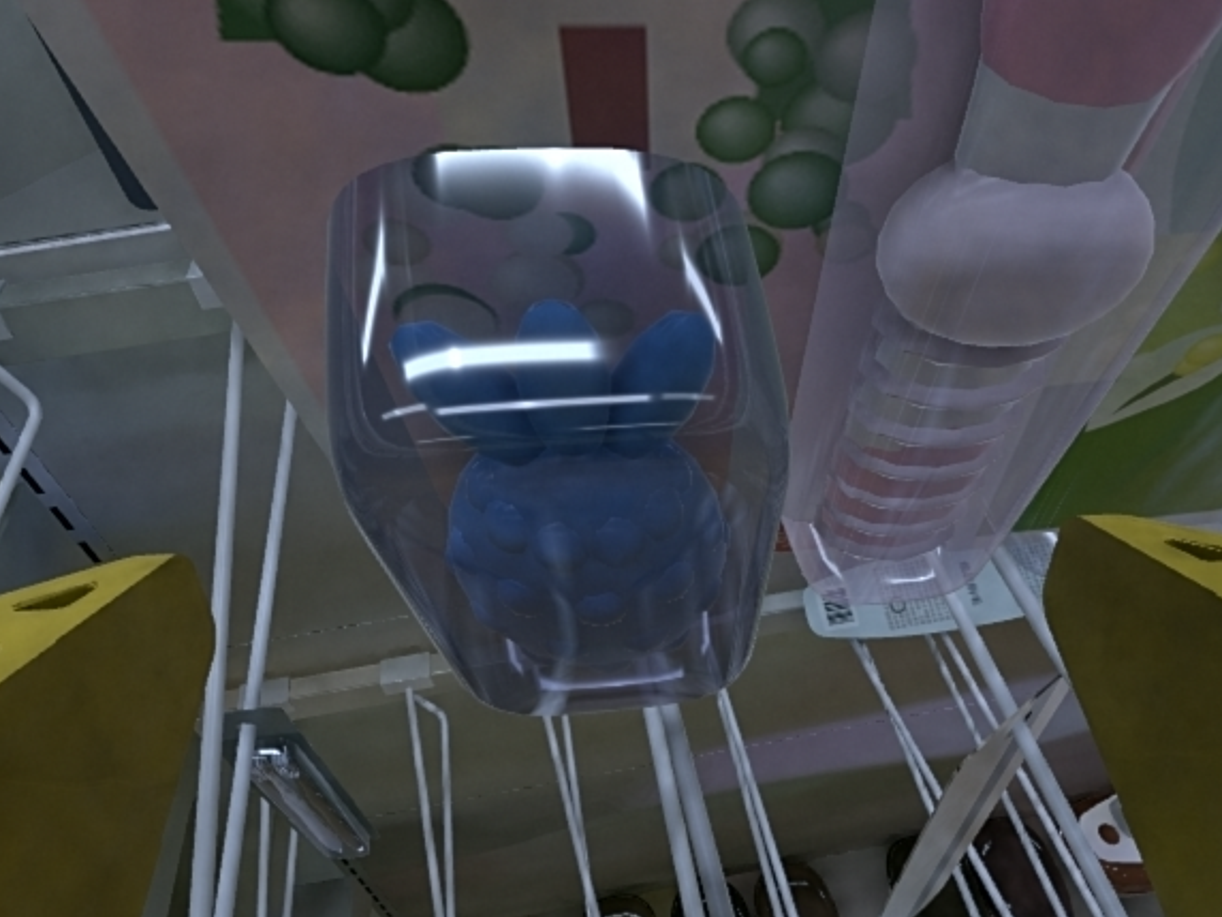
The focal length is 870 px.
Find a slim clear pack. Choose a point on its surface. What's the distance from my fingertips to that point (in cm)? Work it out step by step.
Where the fingertips would meet: at (624, 575), depth ≈ 9.6 cm
Slim clear pack: at (319, 804), depth ≈ 27.7 cm
Ahead = object depth − fingertip depth = 27.7 − 9.6 = 18.1 cm
Right of the fingertips ≈ -9.0 cm
Down from the fingertips ≈ 11.8 cm
Straight-line distance = √(ahead² + right² + down²) = √(18.1² + (-9.0)² + 11.8²) = 23.4 cm
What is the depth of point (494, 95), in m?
0.058
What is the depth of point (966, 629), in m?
0.252
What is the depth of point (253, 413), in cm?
40.8
